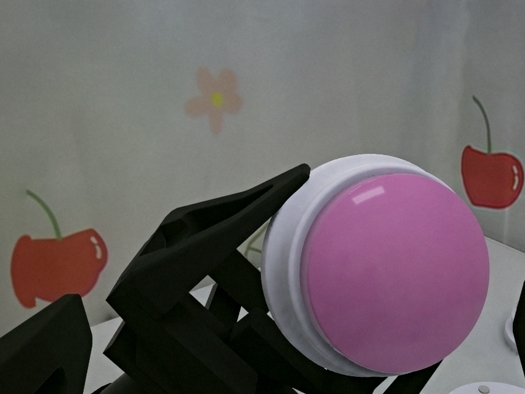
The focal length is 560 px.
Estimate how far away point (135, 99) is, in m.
0.56
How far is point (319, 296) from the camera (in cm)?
18.8
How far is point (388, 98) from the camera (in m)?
0.73
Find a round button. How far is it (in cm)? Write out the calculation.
Location: (349, 234)
Opposite edges: (290, 196), (460, 343)
Size in the image = √((460 - 290)² + (343 - 196)²) = 225 px
Physical size ≈ 8.0 cm
Distance = focal length × physical size / size in the image = 560 × 8.0 / 225 = 19.9 cm
